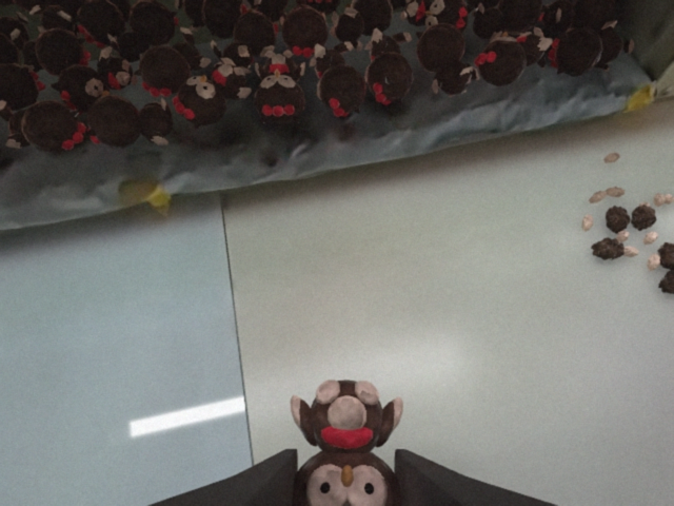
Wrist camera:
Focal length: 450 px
Operator: I want to know how far the brown figurine at pixel (348, 446) is from the camera. [millimeters]
Robot: 93 mm
Operator: Out of the surface at (662, 54) and the surface at (359, 429), which is closer in?
Robot: the surface at (359, 429)
Operator: What's the distance to the surface at (586, 45) from the camera position? [millimeters]
Robot: 219 mm
Operator: Give me the range from the camera to the surface at (529, 13). [millimeters]
Robot: 231 mm
Operator: I'm wondering how far the surface at (586, 45) is from the brown figurine at pixel (348, 446). [millimeters]
Robot: 223 mm
